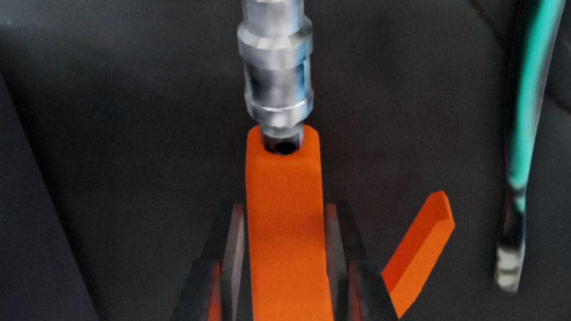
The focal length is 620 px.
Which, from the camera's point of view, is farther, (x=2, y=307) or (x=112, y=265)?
(x=112, y=265)

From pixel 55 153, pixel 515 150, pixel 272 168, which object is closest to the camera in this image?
pixel 272 168

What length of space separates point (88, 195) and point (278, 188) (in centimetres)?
11.3

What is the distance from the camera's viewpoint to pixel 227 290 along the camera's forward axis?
0.162 metres

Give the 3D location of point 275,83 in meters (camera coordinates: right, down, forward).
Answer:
(-0.003, -0.020, 0.163)

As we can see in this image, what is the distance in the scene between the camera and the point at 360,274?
0.152 m

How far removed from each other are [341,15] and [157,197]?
116 millimetres

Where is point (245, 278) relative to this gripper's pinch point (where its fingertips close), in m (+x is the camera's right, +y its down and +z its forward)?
(-0.019, 0.036, 0.096)

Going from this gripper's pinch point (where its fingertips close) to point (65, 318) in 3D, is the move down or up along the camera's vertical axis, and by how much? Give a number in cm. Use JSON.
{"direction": "down", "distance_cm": 4.6}

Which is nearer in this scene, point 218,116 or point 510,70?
point 510,70

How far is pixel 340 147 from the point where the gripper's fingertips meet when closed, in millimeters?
50

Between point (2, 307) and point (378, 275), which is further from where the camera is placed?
point (2, 307)

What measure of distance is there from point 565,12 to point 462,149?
0.212 ft

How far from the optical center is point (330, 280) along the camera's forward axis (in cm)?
18.6

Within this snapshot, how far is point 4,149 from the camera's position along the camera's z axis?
0.695ft

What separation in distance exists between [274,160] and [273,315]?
0.272 feet

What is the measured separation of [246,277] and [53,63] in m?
0.140

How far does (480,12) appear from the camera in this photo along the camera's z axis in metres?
0.202

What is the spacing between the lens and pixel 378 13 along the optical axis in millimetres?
204

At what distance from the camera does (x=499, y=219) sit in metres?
0.270

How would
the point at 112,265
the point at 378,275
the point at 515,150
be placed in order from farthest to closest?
the point at 112,265, the point at 515,150, the point at 378,275

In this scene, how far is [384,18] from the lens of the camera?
0.205 m

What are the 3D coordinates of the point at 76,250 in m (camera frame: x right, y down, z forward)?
(-0.099, 0.043, 0.294)

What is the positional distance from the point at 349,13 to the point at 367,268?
0.296ft

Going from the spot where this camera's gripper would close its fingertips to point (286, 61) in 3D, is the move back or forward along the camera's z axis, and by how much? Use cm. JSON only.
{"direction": "back", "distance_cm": 5.1}

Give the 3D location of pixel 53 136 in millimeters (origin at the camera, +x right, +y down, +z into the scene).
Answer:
(-92, -10, 245)

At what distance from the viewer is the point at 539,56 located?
0.199 metres
